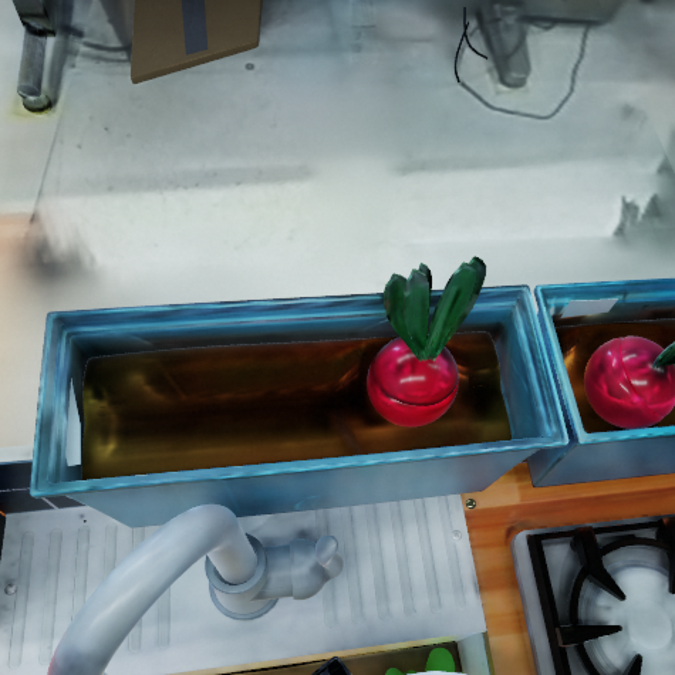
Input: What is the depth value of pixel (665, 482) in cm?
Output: 48.8 cm
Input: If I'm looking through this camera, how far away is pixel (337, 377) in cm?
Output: 36.6 cm
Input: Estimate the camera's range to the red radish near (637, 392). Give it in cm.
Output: 34.4 cm
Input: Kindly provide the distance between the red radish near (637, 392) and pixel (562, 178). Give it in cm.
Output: 117.8 cm
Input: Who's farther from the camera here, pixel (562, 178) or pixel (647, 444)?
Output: pixel (562, 178)
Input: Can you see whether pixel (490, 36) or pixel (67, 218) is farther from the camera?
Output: pixel (490, 36)
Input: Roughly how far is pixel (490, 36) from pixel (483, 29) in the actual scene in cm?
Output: 3.0 cm
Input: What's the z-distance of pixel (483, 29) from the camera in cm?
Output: 165.6 cm
